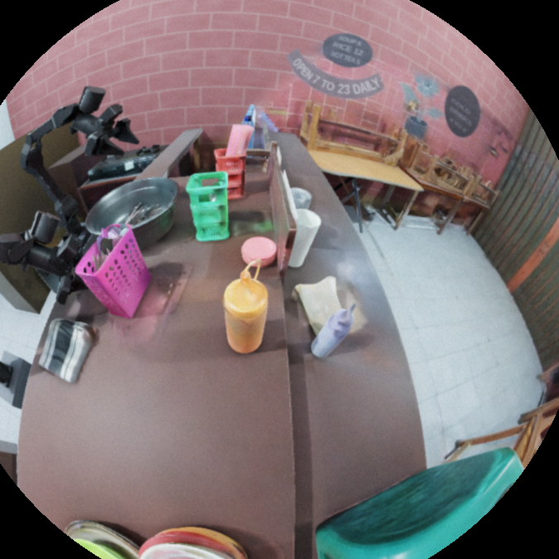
(1) Can you tell how far point (248, 317) is from the camera? Answer in a sentence.
Solution: The camera depth at point (248, 317) is 28.9 cm.
(2) Depth estimate for the pink plastic basket at (125, 284), please. Answer in a sentence.
Solution: Relative to the camera, the pink plastic basket at (125, 284) sits at a depth of 37.3 cm.
(3) Estimate the distance that separates the grey metal basin at (146, 190) and the pink plastic basket at (125, 284). Answer in a sentence.
Solution: A string stretched from the grey metal basin at (146, 190) to the pink plastic basket at (125, 284) would measure 43.1 cm.
(4) Point (307, 246) is how far from the camera? Answer in a sentence.
Solution: Point (307, 246) has a depth from the camera of 57.1 cm.
(5) What's the z-distance of the orange plastic bottle at (247, 339) from the camera? Answer in a sentence.
Solution: The distance between the lens and the orange plastic bottle at (247, 339) is 34.0 cm.
(6) Depth estimate for the grey metal basin at (146, 190), please. Answer in a sentence.
Solution: In camera coordinates, the grey metal basin at (146, 190) has a depth of 62.2 cm.
